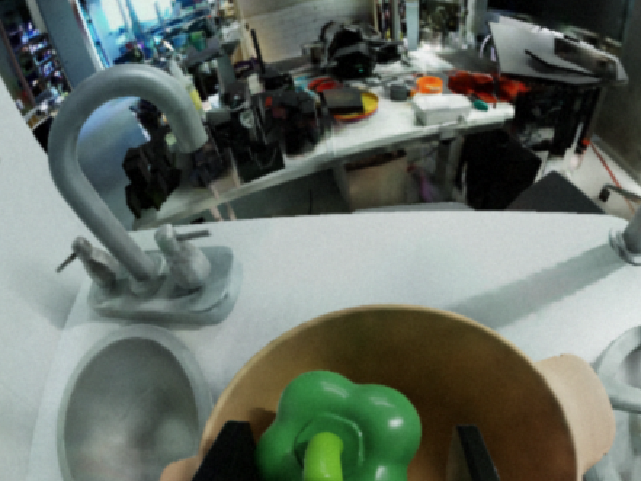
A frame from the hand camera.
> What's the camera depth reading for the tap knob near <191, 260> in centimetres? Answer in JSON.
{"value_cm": 19.9}
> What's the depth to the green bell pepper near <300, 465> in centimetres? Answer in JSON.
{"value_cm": 7.0}
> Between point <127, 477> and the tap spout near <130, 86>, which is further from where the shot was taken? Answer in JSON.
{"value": "point <127, 477>"}
